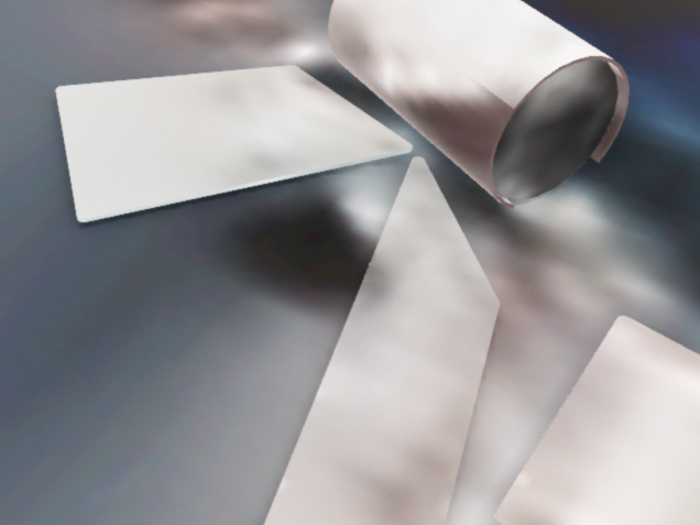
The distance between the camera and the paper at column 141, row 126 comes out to 15.6 cm.
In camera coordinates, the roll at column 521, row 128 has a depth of 13.7 cm.
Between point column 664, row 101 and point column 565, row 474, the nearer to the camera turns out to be point column 565, row 474.
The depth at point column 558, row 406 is 12.0 cm.
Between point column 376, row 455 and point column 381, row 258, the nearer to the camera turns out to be point column 376, row 455.
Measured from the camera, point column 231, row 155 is 15.1 cm away.
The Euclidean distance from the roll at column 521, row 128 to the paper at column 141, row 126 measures 6.2 cm.
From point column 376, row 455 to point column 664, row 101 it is 9.6 cm.
